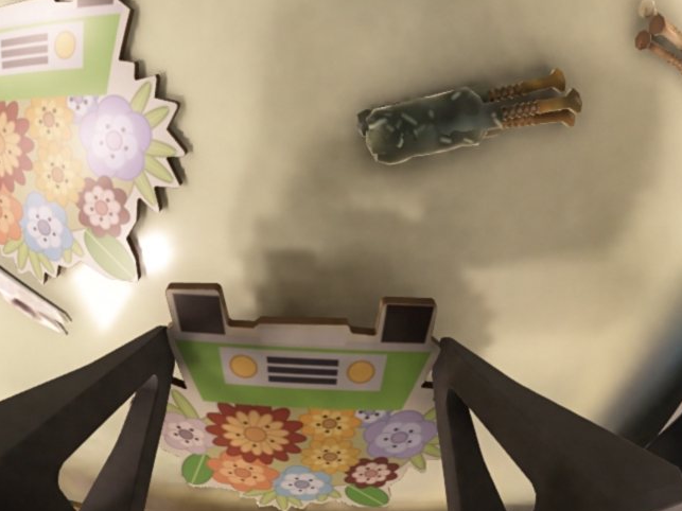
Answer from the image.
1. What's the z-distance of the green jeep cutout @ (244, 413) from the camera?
124 mm
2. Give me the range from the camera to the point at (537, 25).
105 mm
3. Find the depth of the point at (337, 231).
134 mm
